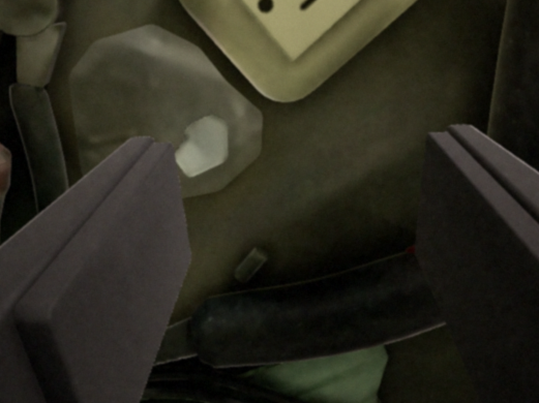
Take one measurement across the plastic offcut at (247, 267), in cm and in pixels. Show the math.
True span ~ 1.9 cm
Endpoints: (237, 279), (263, 250)
Apparent span = sqrt((263 - 237)**2 + (279 - 250)**2) = 39 px
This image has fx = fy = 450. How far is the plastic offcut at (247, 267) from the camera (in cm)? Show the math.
Depth = focal length * true span / apparent span = 450 * 1.9 / 39 = 21.9 cm
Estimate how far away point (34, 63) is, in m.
0.154
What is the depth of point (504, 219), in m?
0.044
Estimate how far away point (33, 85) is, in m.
0.157
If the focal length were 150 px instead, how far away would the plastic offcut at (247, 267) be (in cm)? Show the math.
Depth = focal length * true span / apparent span = 150 * 1.9 / 39 = 7.3 cm
